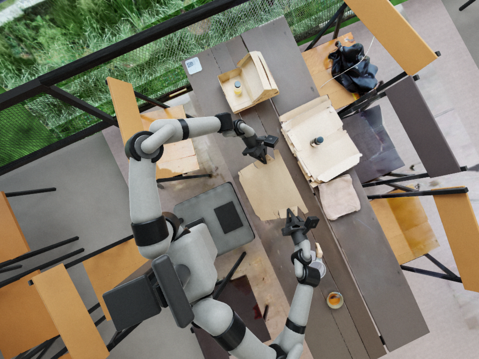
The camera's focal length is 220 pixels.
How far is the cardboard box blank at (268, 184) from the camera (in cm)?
91.4
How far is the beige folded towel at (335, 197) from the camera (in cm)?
112.4
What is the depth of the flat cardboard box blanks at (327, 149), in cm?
112.2
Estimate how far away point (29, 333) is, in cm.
139.1
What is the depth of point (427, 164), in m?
1.085
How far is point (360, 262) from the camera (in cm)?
114.4
